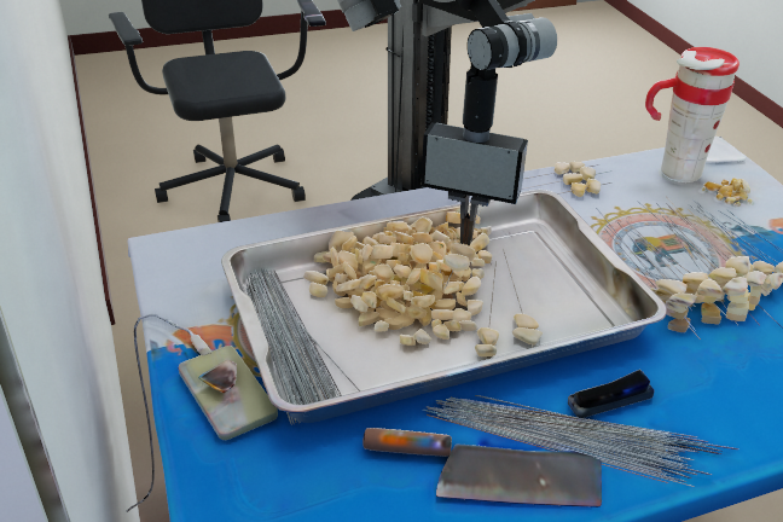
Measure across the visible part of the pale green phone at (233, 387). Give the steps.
True size ~ 8.4 cm
Endpoints: (200, 408), (253, 375)
Size in the image = sqrt((253 - 200)**2 + (408 - 375)**2) = 62 px
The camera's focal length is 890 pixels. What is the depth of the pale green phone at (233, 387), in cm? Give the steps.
Depth = focal length * true size / size in the image = 890 * 8.4 / 62 = 120.6 cm
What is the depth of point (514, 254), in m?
1.51
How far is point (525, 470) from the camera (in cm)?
113.0
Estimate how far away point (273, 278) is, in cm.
141.3
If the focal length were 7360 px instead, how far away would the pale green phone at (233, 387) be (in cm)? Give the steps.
Depth = focal length * true size / size in the image = 7360 * 8.4 / 62 = 997.2 cm
